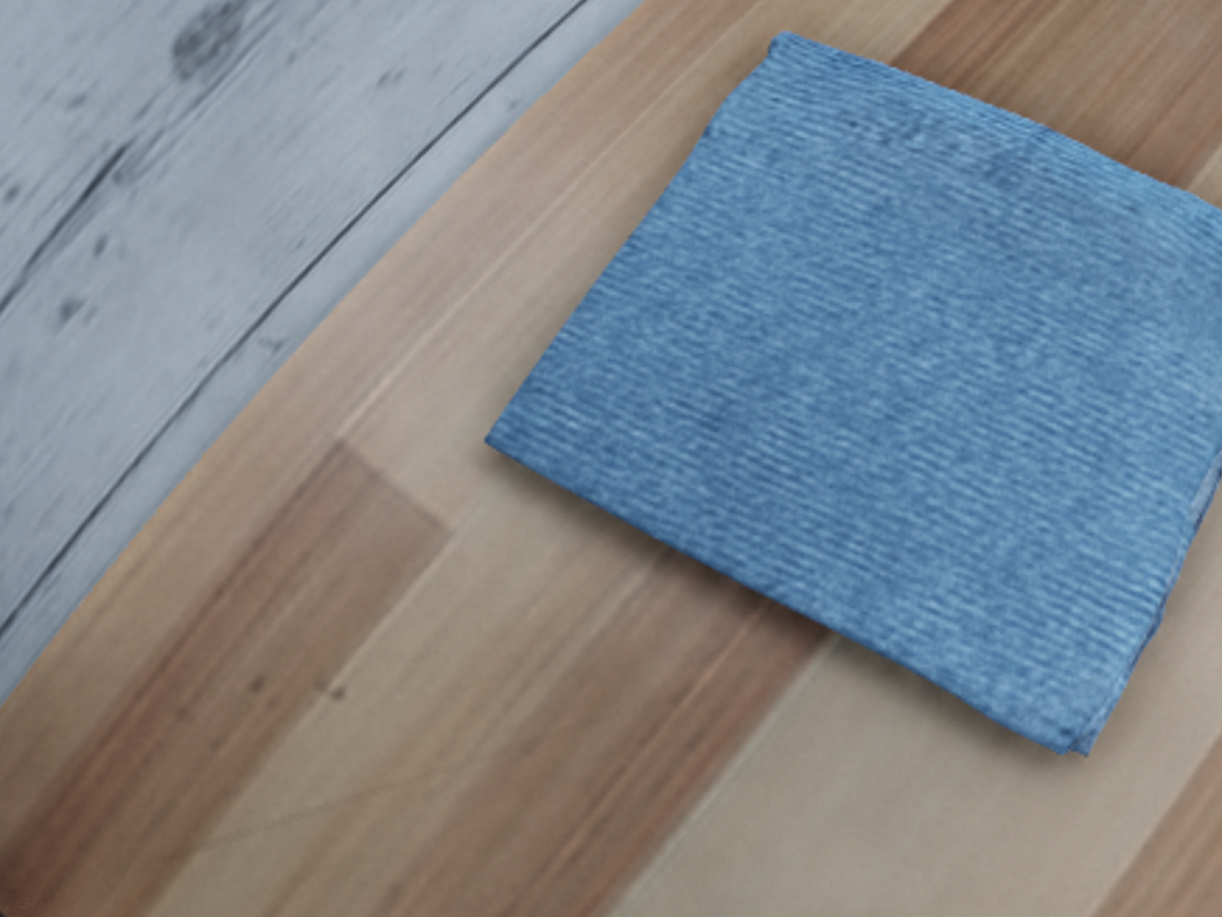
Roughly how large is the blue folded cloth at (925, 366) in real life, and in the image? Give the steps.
Actual size ≈ 10.8 cm
Edges: (646, 216), (1204, 517)
Apparent size = √((1204 - 646)² + (517 - 216)²) = 634 px
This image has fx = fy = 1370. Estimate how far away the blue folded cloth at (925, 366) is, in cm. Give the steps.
Depth = focal length · actual size / apparent size = 1370 · 10.8 / 634 = 23.3 cm
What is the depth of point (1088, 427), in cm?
21.9
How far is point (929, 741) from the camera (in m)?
0.21
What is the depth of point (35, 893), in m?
0.21
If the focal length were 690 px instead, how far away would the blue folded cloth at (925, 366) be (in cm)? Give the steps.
Depth = focal length · actual size / apparent size = 690 · 10.8 / 634 = 11.8 cm
